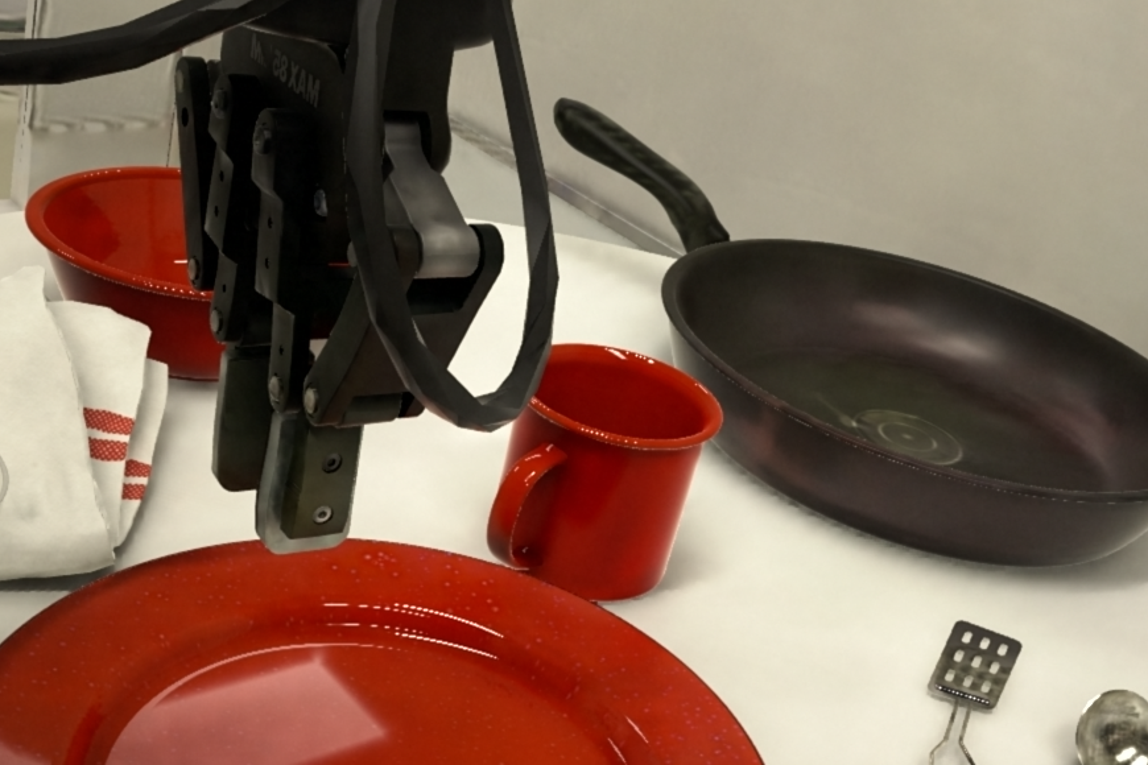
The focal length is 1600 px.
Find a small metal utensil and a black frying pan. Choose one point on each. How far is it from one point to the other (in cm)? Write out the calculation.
Small metal utensil: pixel (961, 628), depth ≈ 72.3 cm
Black frying pan: pixel (1076, 443), depth ≈ 94.6 cm
Difference in the image plane ≈ 13.3 cm
Depth difference = 94.6 - 72.3 = 22.3 cm
Distance = √(difference in the image plane² + depth difference²) = √(13.3² + 22.3²) = 26.0 cm
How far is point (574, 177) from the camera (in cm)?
168.2
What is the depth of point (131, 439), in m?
0.677
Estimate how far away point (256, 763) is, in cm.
51.0
